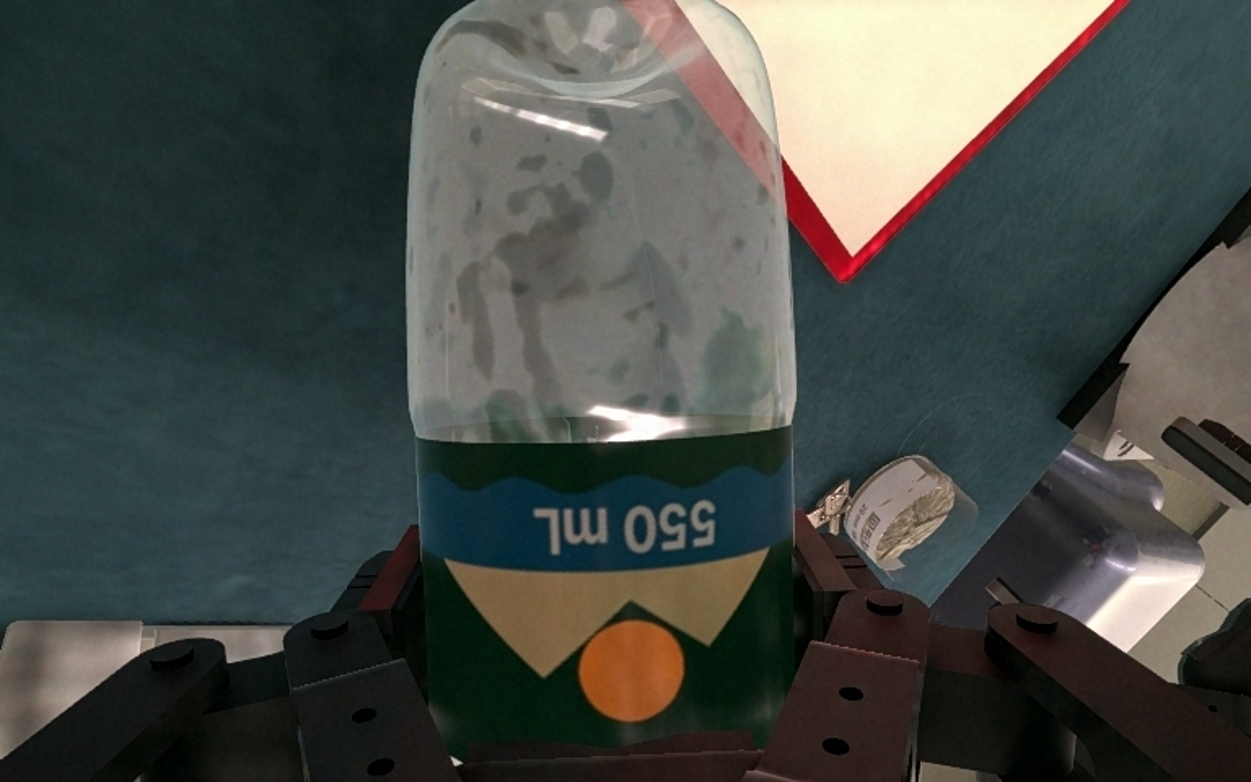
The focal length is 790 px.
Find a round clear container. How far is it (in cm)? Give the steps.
Position in the image: (901, 502)
Edge pixels: (869, 557), (948, 479)
Size in the image = sqrt((948 - 869)^2 + (557 - 479)^2) = 111 px
Real size ≈ 5.7 cm
Depth = focal length * real size / size in the image = 790 * 5.7 / 111 = 40.6 cm
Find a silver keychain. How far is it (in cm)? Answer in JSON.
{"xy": [838, 497], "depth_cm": 40.2}
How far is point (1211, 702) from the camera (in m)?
0.270
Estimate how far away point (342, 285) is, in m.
0.226
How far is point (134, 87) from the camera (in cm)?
17.8
